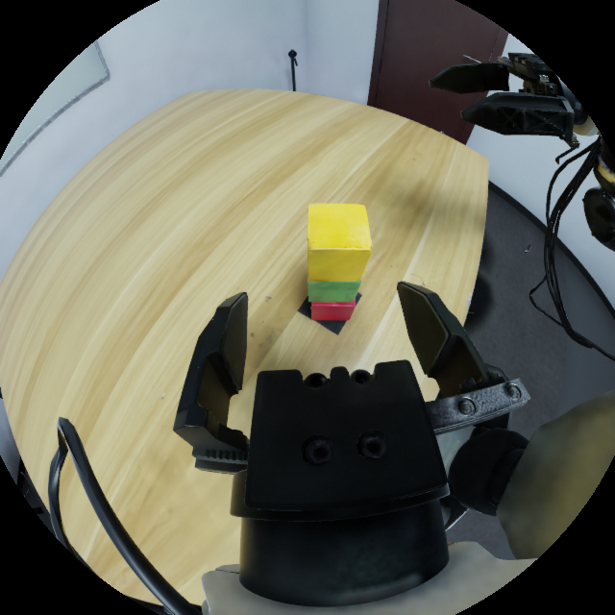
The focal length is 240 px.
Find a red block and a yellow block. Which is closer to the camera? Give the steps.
Red block: at (337, 307), depth ≈ 20.6 cm
Yellow block: at (343, 235), depth ≈ 13.2 cm
Depths: 13.2 < 20.6
Closer to the camera: yellow block
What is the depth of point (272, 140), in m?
0.378
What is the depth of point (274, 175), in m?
0.330
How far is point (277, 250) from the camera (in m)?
0.273
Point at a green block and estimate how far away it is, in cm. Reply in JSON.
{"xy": [346, 291], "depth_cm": 18.2}
